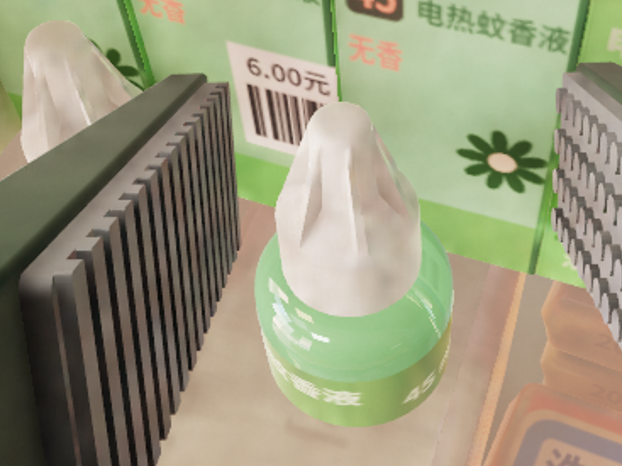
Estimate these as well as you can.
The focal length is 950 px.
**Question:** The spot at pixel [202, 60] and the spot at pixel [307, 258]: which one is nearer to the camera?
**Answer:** the spot at pixel [307, 258]

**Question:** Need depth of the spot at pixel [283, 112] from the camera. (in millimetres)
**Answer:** 206mm

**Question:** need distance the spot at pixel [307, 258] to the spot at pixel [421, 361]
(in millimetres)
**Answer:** 37mm

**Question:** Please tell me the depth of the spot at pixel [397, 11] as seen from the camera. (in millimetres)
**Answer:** 172mm

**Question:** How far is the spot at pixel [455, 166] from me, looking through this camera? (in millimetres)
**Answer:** 200mm

